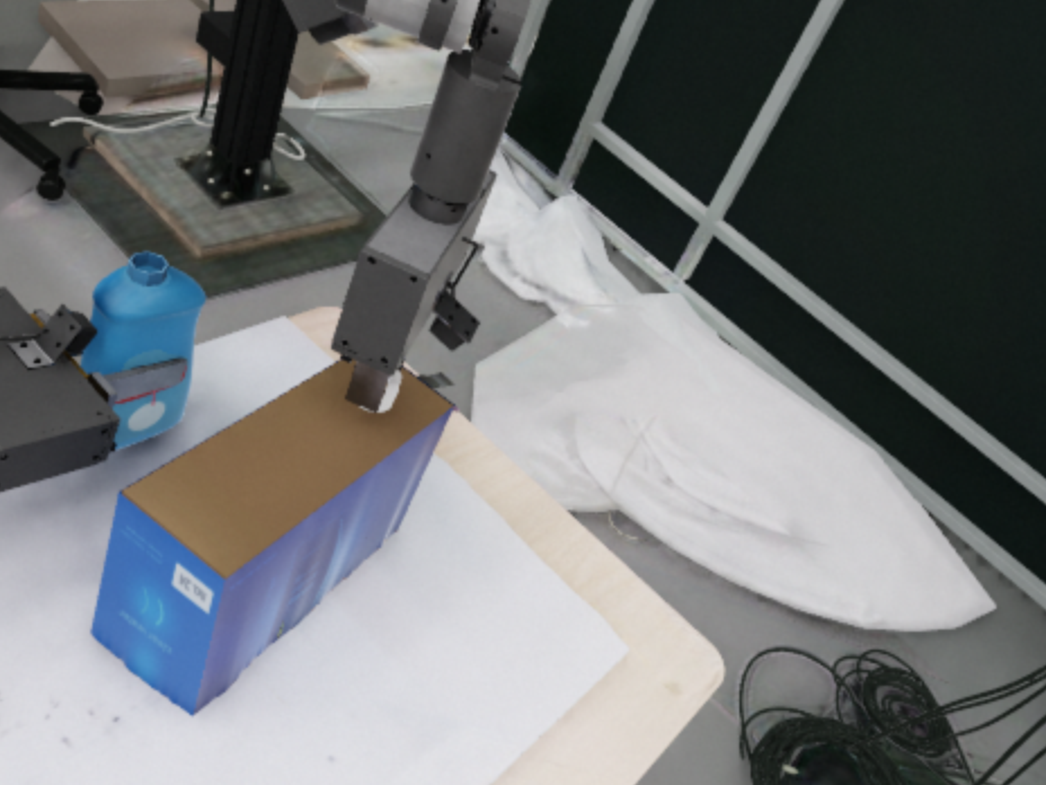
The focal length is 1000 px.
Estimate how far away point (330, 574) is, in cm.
79.1
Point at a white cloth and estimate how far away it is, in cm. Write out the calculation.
Pixel: (672, 474)
Edges: (496, 353), (971, 572)
Apparent size = sqrt((971 - 496)**2 + (572 - 353)**2) = 523 px
Physical size ~ 114.2 cm
Depth = focal length * physical size / apparent size = 1000 * 114.2 / 523 = 218.4 cm
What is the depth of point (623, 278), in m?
2.600
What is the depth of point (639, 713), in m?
0.878
